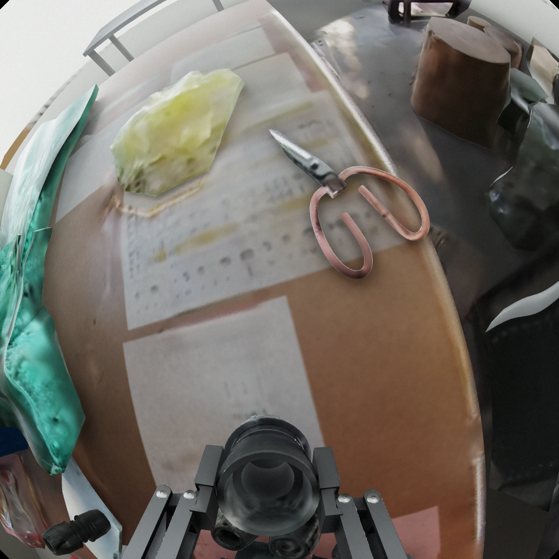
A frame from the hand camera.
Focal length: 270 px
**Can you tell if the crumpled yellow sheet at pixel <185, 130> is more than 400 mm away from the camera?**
No.

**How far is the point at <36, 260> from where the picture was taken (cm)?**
Roughly 31.7 cm.

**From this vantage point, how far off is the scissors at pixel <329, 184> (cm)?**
Roughly 23.1 cm.

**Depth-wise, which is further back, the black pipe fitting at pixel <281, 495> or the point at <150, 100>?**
The point at <150, 100>.

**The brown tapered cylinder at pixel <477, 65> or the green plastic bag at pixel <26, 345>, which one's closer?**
The green plastic bag.

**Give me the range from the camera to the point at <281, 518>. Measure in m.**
Roughly 0.074 m.

